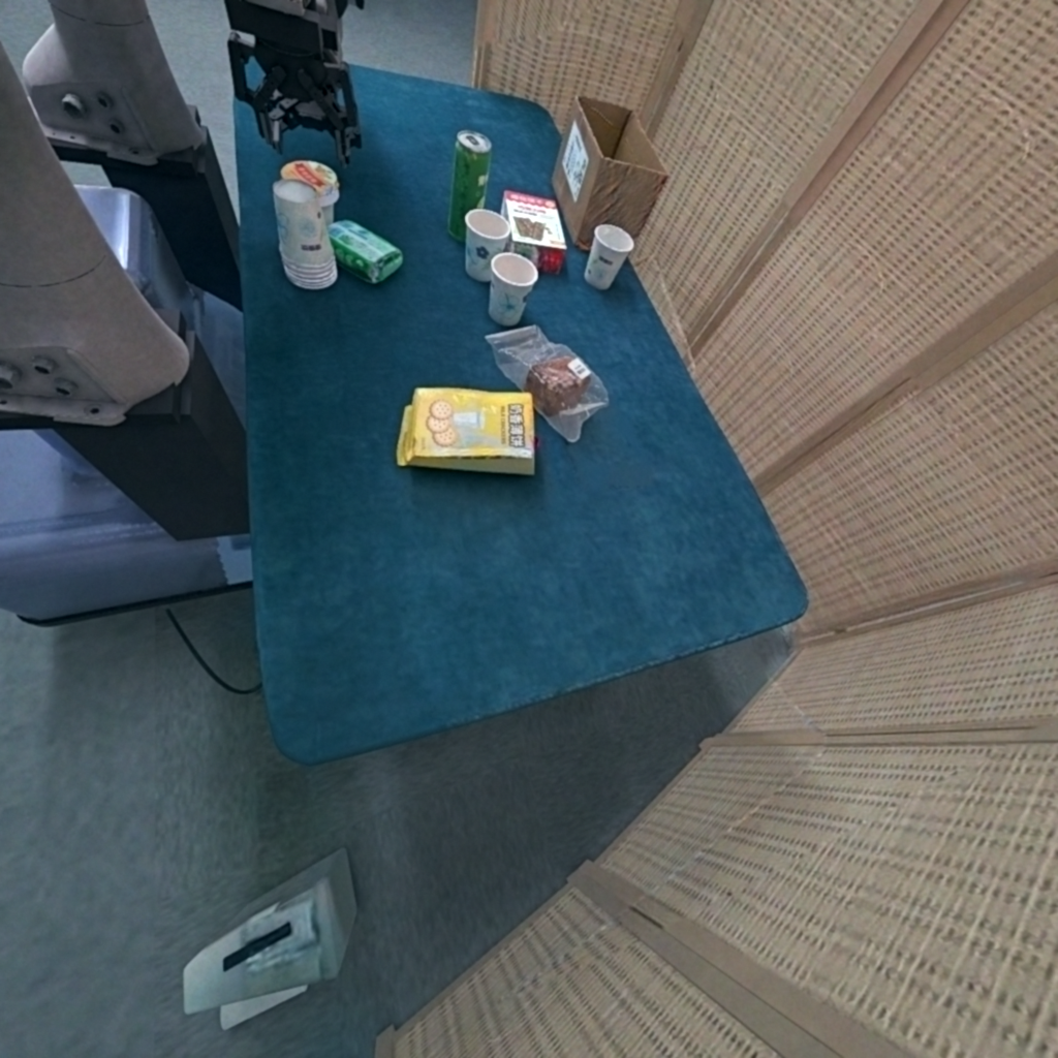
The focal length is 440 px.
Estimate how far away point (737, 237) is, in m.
1.179
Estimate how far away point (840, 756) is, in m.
0.834
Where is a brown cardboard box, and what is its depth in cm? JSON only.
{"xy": [619, 157], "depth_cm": 92.5}
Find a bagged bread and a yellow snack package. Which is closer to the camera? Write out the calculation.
Bagged bread: at (571, 392), depth ≈ 63.2 cm
Yellow snack package: at (456, 438), depth ≈ 55.0 cm
Depths: 55.0 < 63.2
Closer to the camera: yellow snack package
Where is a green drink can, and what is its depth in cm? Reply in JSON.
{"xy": [472, 185], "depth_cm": 72.1}
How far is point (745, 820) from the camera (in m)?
0.842
